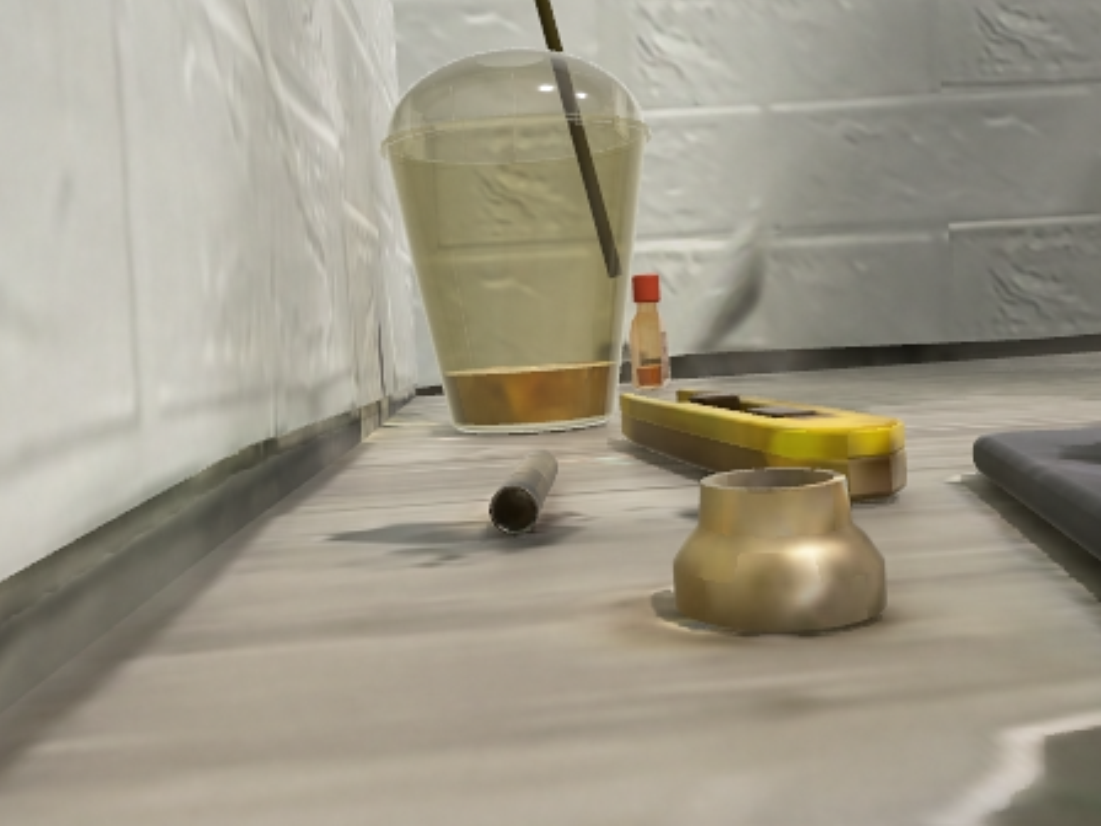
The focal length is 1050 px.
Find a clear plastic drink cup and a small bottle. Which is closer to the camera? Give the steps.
Clear plastic drink cup: pixel (544, 202), depth ≈ 33.7 cm
Small bottle: pixel (647, 362), depth ≈ 53.4 cm
Comparison: 33.7 < 53.4
Answer: clear plastic drink cup
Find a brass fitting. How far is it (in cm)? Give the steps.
Pixel: (819, 578)
Opposite edges: (680, 549), (879, 549)
Span in the image = 879 - 680 = 199 px
Actual span ≈ 2.3 cm
Distance = focal length × actual span / span in the image = 1050 × 2.3 / 199 = 12.1 cm
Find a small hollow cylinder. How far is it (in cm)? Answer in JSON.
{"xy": [505, 512], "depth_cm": 18.8}
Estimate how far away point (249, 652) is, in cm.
12.1
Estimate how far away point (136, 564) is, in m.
0.146
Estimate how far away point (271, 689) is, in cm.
10.7
